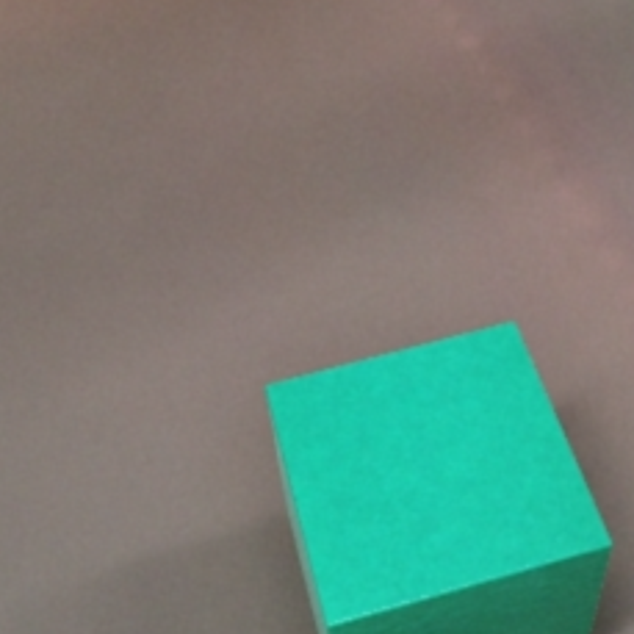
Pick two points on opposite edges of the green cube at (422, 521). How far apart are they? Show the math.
True size ≈ 5.0 cm
Edge pixels: (299, 552), (583, 481)
Apparent size = sqrt((583 - 299)^2 + (552 - 481)^2) = 293 px
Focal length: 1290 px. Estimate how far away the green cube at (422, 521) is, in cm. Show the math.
Depth = focal length * true size / apparent size = 1290 * 5.0 / 293 = 22.0 cm
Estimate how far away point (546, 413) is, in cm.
23.0
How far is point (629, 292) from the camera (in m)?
0.31
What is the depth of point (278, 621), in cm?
25.9
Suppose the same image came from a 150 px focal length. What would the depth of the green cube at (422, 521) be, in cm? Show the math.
Depth = focal length * true size / apparent size = 150 * 5.0 / 293 = 2.6 cm
